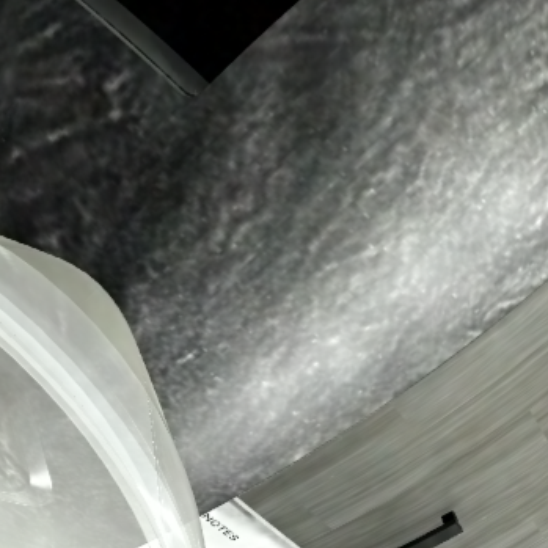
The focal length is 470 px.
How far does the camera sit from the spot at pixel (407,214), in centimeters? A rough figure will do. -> 20
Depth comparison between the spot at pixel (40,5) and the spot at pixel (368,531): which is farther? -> spot at pixel (368,531)
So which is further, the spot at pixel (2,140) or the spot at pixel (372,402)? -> spot at pixel (372,402)
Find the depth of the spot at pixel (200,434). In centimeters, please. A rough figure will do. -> 25
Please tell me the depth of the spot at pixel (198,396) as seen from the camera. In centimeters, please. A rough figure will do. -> 24
